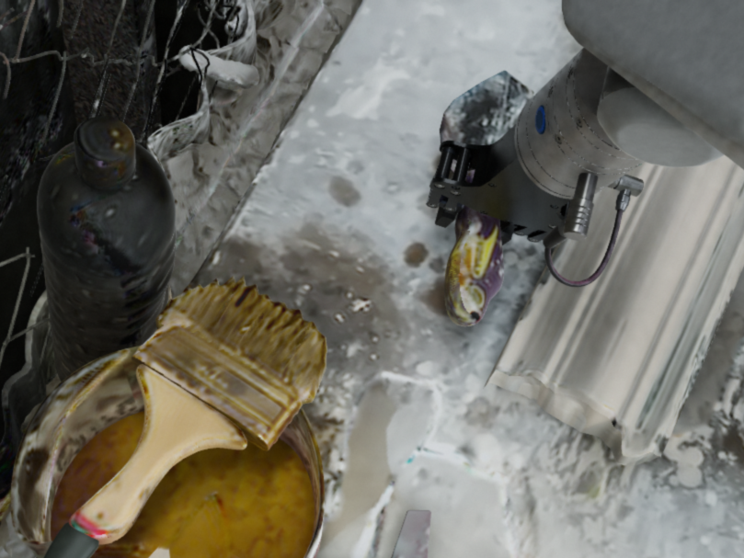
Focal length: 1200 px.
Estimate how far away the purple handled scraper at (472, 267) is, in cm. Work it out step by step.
Physical size ≈ 3.4 cm
Opposite edges: (446, 262), (503, 274)
Size in pixels = √((503 − 446)² + (274 − 262)²) = 58 px
Depth = focal length × physical size ÷ size in pixels = 1200 × 3.4 ÷ 58 = 70.3 cm
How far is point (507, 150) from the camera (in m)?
0.621
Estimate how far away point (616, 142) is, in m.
0.481
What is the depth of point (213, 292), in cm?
64.3
